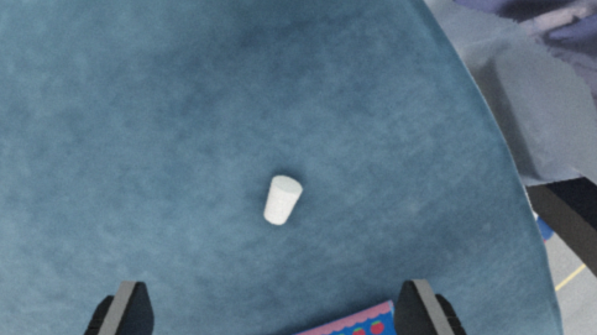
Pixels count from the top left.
1. Estimate how much forward motion is left before the fingertips draw level with the white stopper. Give it in cm.
10.4 centimetres.
2. Lateral offset, tool tip to the white stopper, in cm?
Something like 0.7 centimetres right.
3. How much does the wrist need to advance for the fingertips to be even with pixel (469, 323), in cm?
Approx. 11.6 centimetres.
4. What direction, left or right, puts the gripper in line with pixel (469, 323)?
It's right for pixel (469, 323).
5. Up or down from the gripper's aim in the wrist cam: how far to pixel (469, 323), in cm?
About 16.8 centimetres down.
